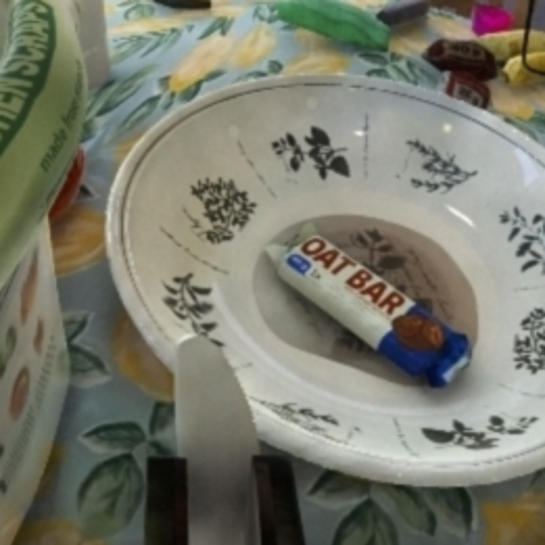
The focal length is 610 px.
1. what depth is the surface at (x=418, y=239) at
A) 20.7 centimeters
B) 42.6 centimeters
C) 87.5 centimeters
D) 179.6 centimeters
B) 42.6 centimeters
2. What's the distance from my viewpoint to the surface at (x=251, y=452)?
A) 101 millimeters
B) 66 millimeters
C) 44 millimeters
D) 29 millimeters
A) 101 millimeters
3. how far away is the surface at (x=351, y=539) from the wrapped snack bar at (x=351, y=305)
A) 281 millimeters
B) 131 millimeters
B) 131 millimeters
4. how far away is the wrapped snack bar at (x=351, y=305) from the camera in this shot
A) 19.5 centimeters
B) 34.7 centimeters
B) 34.7 centimeters
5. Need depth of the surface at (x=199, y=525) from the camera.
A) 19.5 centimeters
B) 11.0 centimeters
B) 11.0 centimeters
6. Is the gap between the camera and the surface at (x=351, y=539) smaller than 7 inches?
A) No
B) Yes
A) No
